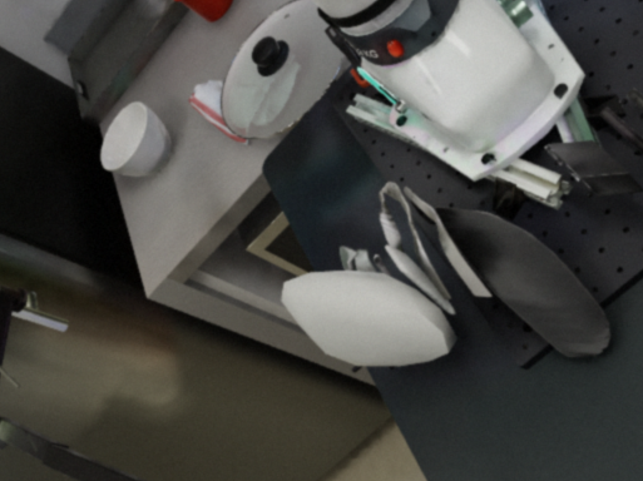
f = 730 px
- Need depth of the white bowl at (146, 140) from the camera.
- 1230 mm or so.
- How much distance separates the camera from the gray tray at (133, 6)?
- That's 1616 mm.
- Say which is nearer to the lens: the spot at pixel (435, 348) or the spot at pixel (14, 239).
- The spot at pixel (435, 348).
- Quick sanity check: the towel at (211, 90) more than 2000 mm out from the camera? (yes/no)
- no
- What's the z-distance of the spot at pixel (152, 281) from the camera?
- Looks like 1185 mm.
